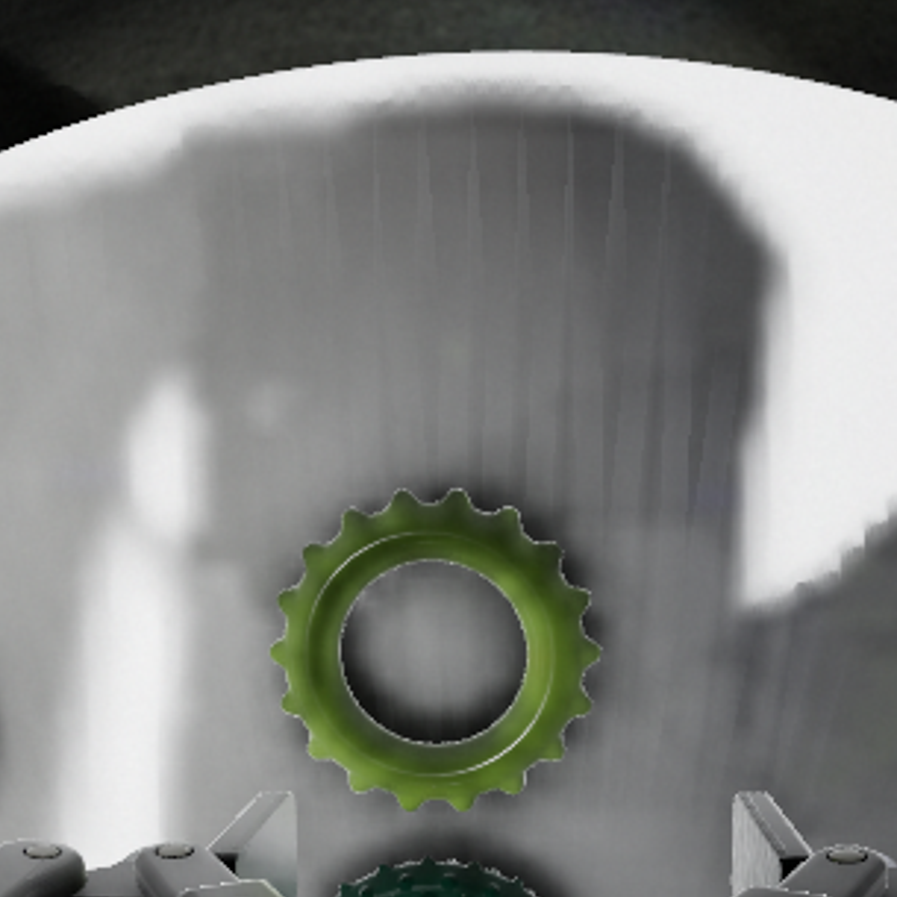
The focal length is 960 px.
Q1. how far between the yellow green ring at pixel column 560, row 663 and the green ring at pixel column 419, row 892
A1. Approx. 2.2 inches

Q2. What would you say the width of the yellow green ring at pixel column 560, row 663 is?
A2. Approx. 2.6 inches

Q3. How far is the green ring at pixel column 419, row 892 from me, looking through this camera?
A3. Approx. 6.9 inches

